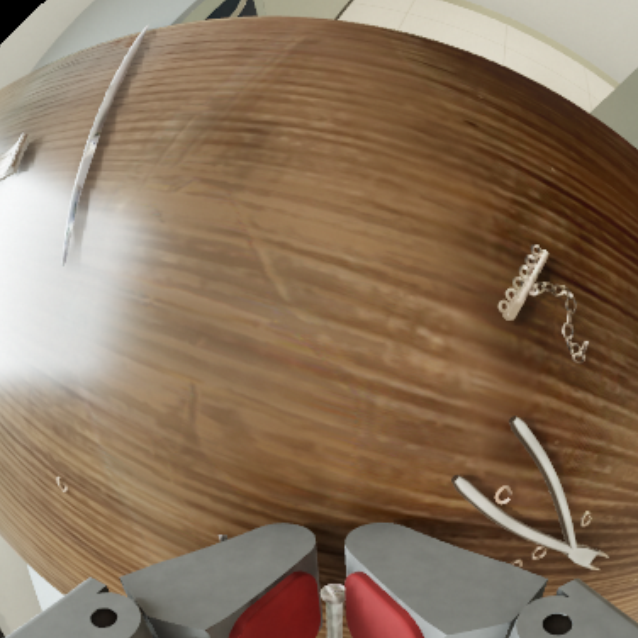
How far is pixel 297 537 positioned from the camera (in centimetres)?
6.9

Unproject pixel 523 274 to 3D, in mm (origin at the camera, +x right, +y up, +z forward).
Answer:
(59, 14, 78)

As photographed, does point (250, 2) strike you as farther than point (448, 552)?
Yes

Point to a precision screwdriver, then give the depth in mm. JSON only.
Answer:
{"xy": [333, 598], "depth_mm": 64}

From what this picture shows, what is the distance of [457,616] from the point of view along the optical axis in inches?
1.35

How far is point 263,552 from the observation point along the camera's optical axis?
6.2 centimetres

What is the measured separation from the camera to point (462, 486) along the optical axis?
0.073 metres

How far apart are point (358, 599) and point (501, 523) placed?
0.051m

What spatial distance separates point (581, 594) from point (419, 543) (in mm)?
42

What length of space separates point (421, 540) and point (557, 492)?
51 mm

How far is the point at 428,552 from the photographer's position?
5.7 cm

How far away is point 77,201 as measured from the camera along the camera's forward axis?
94mm

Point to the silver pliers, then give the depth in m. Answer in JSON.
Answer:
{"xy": [567, 548], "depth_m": 0.066}

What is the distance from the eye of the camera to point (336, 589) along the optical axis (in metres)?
0.068

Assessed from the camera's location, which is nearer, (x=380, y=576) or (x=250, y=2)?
(x=380, y=576)

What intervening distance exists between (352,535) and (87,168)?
16.0 cm

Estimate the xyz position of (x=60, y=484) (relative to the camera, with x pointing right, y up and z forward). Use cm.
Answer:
(-11.1, -6.4, 8.8)

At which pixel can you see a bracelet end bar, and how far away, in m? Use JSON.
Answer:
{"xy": [520, 291], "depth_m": 0.077}

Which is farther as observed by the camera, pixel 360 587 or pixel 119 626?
pixel 360 587

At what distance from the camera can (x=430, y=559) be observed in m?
0.054
